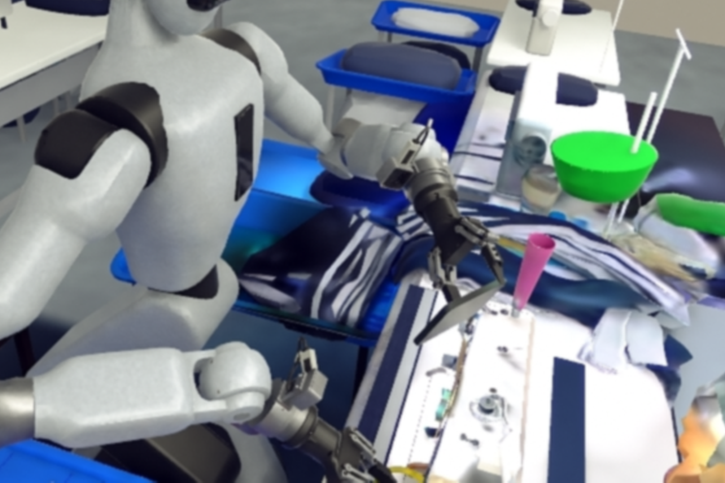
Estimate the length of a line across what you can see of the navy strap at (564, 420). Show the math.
Actual size: about 6.3 cm
Endpoints: (549, 420), (584, 420)
Size in the image = 584 - 549 = 35 px
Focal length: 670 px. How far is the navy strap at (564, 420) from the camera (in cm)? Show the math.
Depth = focal length * actual size / size in the image = 670 * 6.3 / 35 = 120.6 cm
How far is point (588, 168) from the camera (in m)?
1.466
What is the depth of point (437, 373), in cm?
124.5
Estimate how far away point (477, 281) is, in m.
1.457
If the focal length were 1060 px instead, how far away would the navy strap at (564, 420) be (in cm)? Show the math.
Depth = focal length * actual size / size in the image = 1060 * 6.3 / 35 = 190.8 cm
